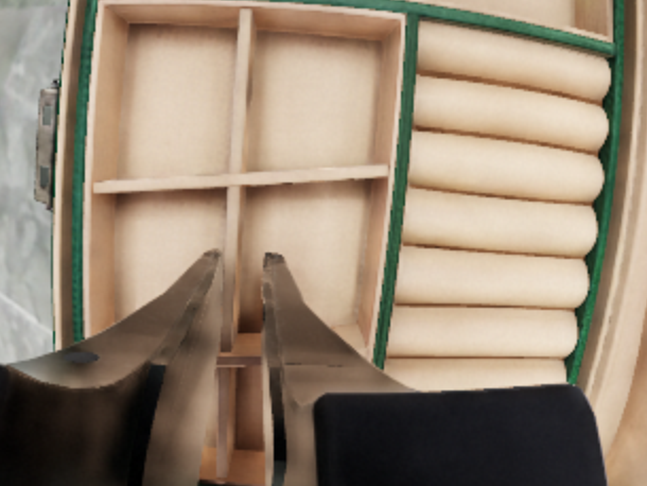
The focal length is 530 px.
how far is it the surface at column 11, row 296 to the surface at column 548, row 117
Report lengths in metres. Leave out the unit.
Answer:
0.212
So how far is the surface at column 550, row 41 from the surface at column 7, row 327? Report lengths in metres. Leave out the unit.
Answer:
0.232
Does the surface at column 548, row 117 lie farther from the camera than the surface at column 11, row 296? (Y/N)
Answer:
N.
